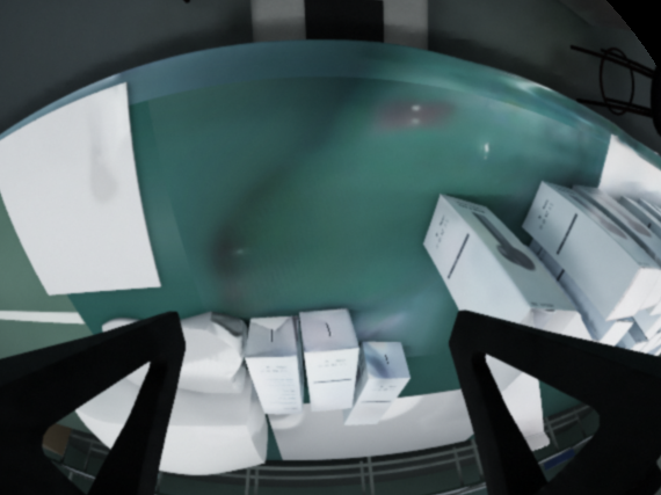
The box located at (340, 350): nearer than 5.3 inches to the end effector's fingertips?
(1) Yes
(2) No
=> (2) No
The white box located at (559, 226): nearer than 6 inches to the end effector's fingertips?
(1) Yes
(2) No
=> (2) No
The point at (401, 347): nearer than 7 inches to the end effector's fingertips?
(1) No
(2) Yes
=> (1) No
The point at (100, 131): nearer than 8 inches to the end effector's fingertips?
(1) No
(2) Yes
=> (1) No
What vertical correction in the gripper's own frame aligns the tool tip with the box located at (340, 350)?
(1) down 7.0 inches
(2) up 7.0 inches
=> (1) down 7.0 inches
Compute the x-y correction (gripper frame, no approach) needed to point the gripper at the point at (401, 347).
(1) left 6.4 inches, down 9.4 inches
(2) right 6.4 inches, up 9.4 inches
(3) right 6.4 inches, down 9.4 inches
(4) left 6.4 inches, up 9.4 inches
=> (3) right 6.4 inches, down 9.4 inches
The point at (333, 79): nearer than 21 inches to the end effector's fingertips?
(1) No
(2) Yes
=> (2) Yes
